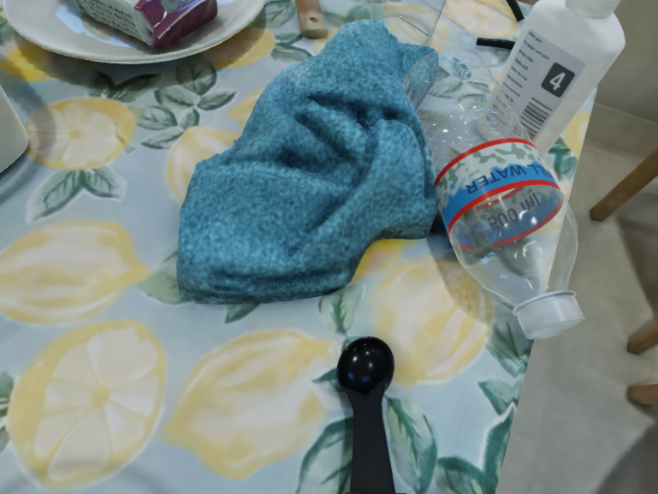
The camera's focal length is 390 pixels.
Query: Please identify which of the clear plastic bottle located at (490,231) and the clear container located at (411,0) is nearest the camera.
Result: clear plastic bottle
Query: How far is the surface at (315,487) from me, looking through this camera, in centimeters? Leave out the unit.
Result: 18.9
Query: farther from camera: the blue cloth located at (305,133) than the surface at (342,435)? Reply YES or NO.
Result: YES
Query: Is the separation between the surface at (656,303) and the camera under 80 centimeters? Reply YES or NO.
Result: NO
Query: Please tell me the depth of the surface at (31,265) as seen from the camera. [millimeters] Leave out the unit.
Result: 240
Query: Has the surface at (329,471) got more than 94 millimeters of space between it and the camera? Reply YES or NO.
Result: YES
